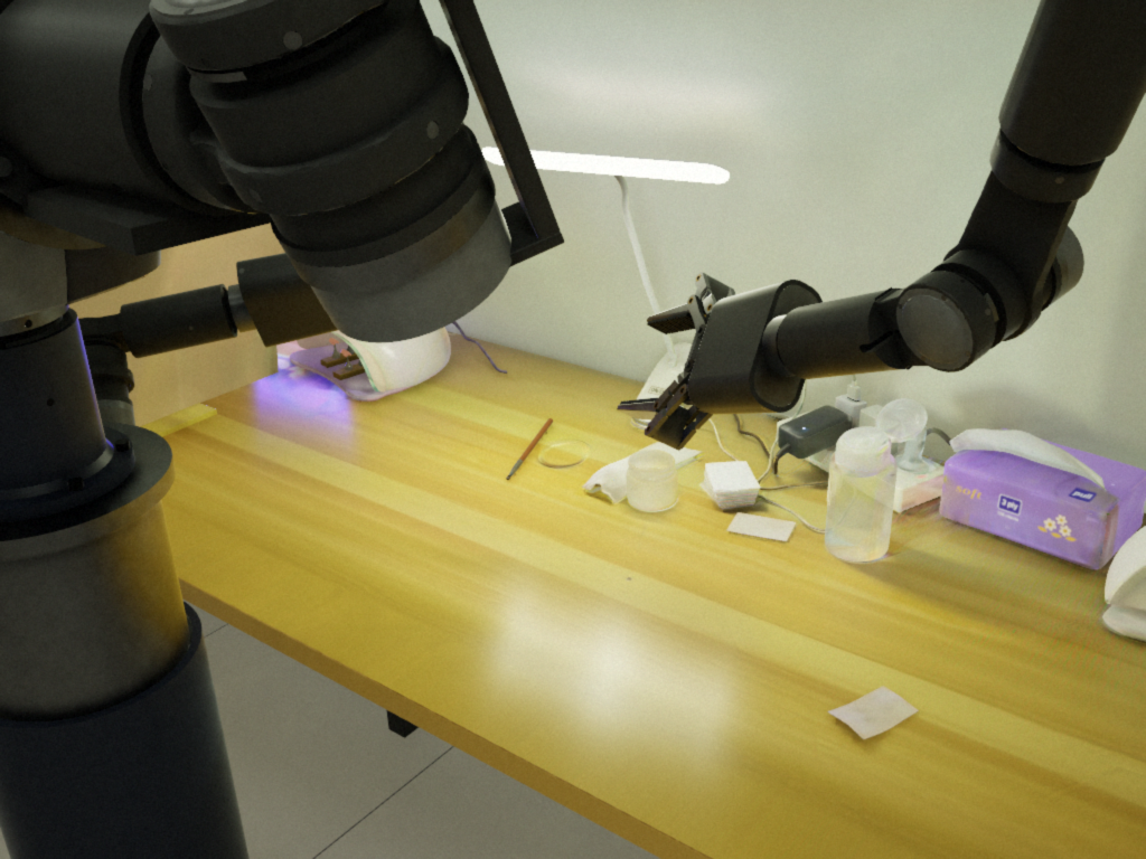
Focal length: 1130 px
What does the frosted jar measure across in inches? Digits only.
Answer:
2.0
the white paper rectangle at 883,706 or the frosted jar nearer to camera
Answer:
white paper rectangle
